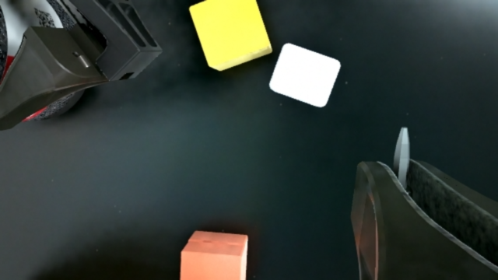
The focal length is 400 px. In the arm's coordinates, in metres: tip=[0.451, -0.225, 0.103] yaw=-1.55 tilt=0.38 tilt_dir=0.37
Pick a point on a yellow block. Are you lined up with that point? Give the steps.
Yellow block: pixel (239, 41)
Spot straight below the gripper: (335, 142)
Gap right in the picture ~ -0.054 m
Gap up in the picture ~ 0.058 m
Picture right, in the arm's axes = (cos(yaw), sin(yaw)) = (cos(-1.55), sin(-1.55)) = (0.021, -1.000)
Picture up, in the arm's axes = (-sin(yaw), cos(yaw)) = (1.000, 0.021)
Move = gap right * picture right + gap up * picture up = -0.054 * (0.021, -1.000) + 0.058 * (1.000, 0.021) = (0.057, 0.055) m
Goal = tip + move = (0.451, -0.225) + (0.057, 0.055) = (0.508, -0.170) m
Length of the move = sqrt(0.057**2 + 0.055**2) = 0.079 m
Lined up (within 0.02 m)? 0.079 >= 0.02, so no
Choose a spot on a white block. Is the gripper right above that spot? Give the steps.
White block: pixel (294, 75)
Spot straight below the gripper: (335, 142)
Gap right in the picture ~ -0.024 m
Gap up in the picture ~ 0.039 m
Picture right, in the arm's axes = (cos(yaw), sin(yaw)) = (cos(-1.55), sin(-1.55)) = (0.021, -1.000)
Picture up, in the arm's axes = (-sin(yaw), cos(yaw)) = (1.000, 0.021)
Move = gap right * picture right + gap up * picture up = -0.024 * (0.021, -1.000) + 0.039 * (1.000, 0.021) = (0.038, 0.025) m
Goal = tip + move = (0.451, -0.225) + (0.038, 0.025) = (0.489, -0.200) m
Length of the move = sqrt(0.038**2 + 0.025**2) = 0.045 m
Lined up (within 0.02 m)? 0.045 >= 0.02, so no
